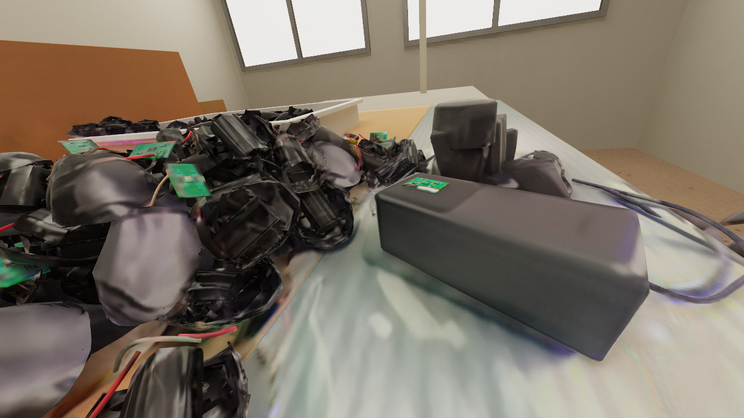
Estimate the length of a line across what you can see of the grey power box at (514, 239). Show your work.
True size ≈ 6.9 cm
Endpoints: (481, 303), (538, 193)
Size in the image = √((538 − 481)² + (303 − 193)²) = 124 px
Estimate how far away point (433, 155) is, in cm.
30.7
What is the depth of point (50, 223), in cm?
14.0
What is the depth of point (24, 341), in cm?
10.2
